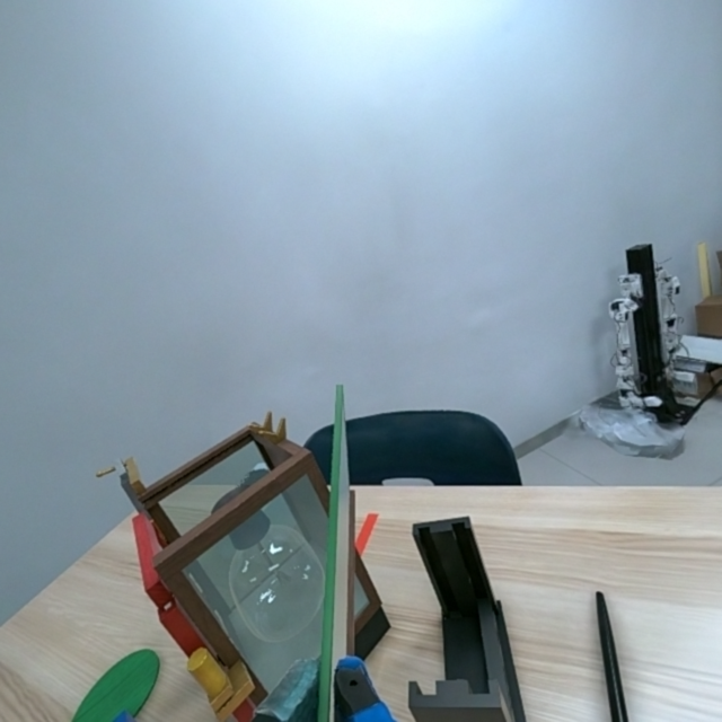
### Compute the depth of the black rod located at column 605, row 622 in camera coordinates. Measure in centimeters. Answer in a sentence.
That's 32.3 cm.

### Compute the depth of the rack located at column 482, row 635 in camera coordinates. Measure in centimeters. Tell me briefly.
Looks like 33.8 cm.

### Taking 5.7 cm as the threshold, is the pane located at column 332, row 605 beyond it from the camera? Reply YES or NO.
YES

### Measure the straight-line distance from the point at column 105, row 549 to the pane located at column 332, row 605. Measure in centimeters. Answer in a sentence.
I get 90.6 cm.

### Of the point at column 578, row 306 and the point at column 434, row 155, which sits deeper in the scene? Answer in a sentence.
The point at column 578, row 306 is more distant.

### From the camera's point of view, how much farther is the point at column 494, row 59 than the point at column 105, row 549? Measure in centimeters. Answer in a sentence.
The point at column 494, row 59 sits 41.5 cm further back.

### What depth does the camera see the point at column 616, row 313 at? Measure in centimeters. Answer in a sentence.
The camera is 137.8 cm from the point at column 616, row 313.

